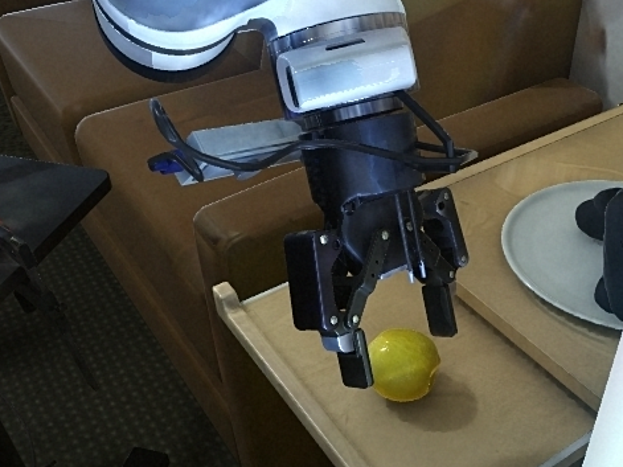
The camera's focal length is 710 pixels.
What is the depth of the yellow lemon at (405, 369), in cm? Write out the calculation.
True span ~ 6.7 cm
Edge pixels: (401, 328), (409, 400)
Apparent span = sqrt((409 - 401)**2 + (400 - 328)**2) = 72 px
Distance from the camera = focal length * true span / apparent span = 710 * 6.7 / 72 = 66.1 cm
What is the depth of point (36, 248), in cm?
80.4
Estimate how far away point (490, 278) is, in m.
0.75
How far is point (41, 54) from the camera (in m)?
1.79
